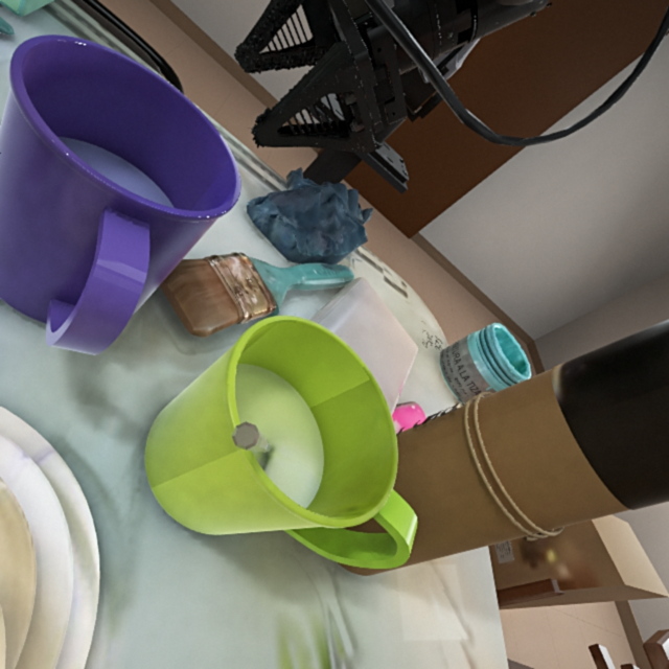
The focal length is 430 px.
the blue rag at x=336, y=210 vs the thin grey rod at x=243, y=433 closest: the thin grey rod
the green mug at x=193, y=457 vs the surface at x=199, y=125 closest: the green mug at x=193, y=457
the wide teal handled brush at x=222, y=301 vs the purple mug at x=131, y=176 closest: the purple mug
